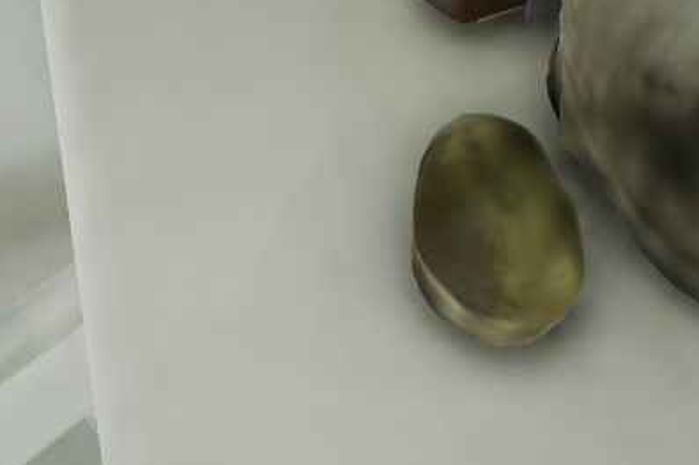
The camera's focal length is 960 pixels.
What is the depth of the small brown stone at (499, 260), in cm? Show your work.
Physical size ~ 3.8 cm
Edges: (499, 114), (499, 346)
Size in the image = 346 - 114 = 232 px
Distance from the camera = focal length * physical size / size in the image = 960 * 3.8 / 232 = 15.7 cm
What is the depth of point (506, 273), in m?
0.146
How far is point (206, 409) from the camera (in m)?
0.162
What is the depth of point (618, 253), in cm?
17.0
